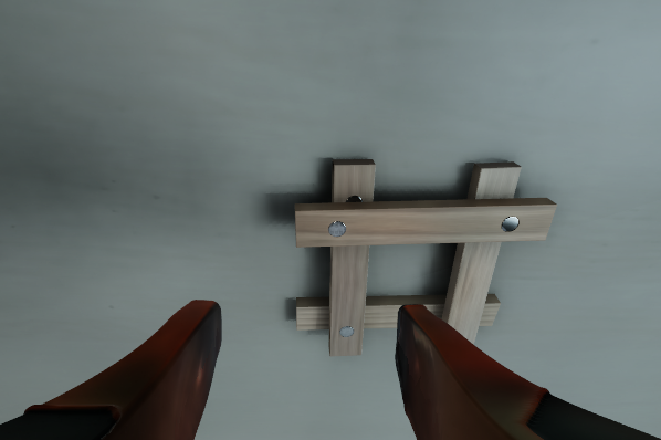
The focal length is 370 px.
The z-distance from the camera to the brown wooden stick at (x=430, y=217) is 155 mm.
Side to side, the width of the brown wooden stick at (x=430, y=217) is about 19 mm.
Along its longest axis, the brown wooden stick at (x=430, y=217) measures 109 mm.
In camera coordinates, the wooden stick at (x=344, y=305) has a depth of 184 mm.
